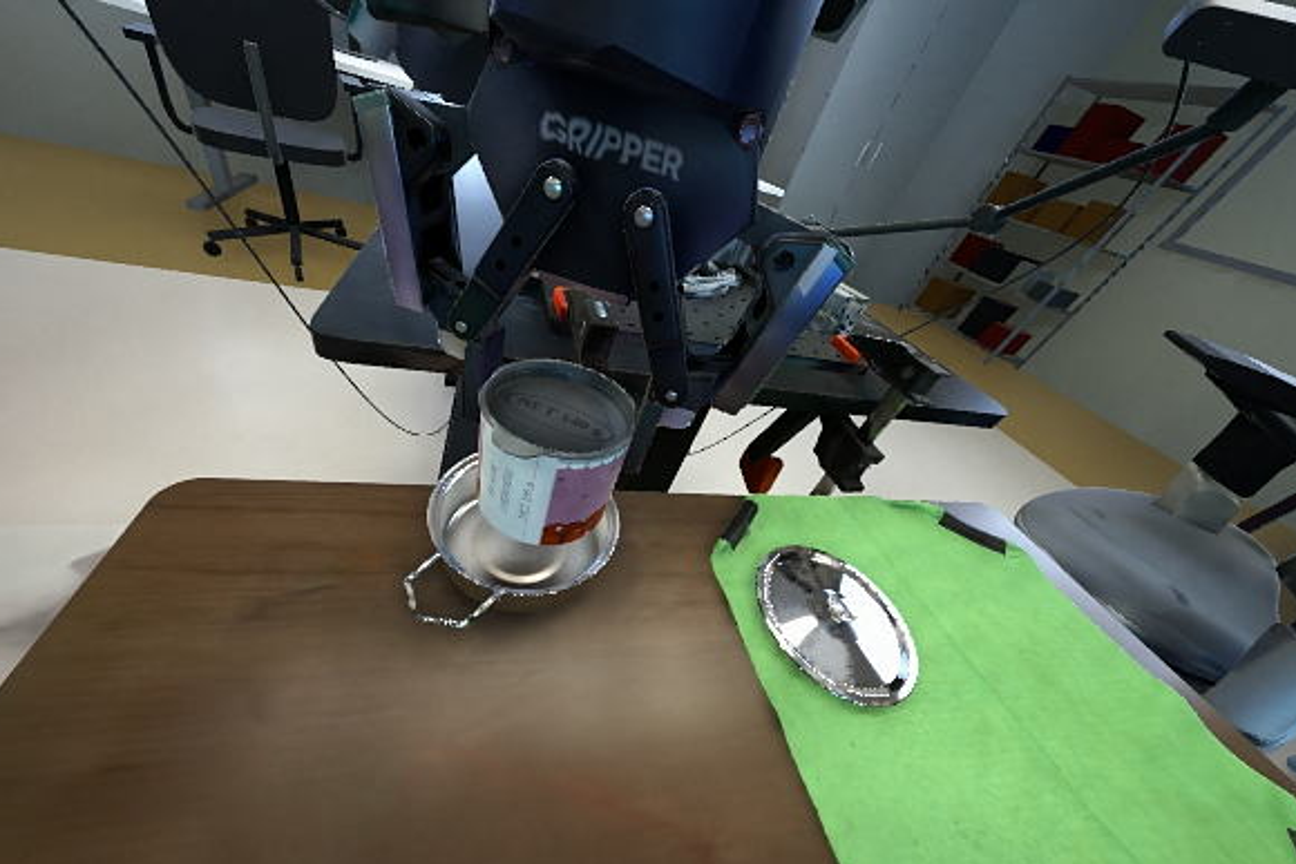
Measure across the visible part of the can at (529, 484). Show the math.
Physical size ~ 5.6 cm
Edges: (478, 472), (607, 502)
Size in pixels = sqrt((607 - 478)**2 + (502 - 472)**2) = 132 px
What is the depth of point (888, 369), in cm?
34.5
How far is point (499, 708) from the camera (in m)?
0.176
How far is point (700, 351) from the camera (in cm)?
33.4
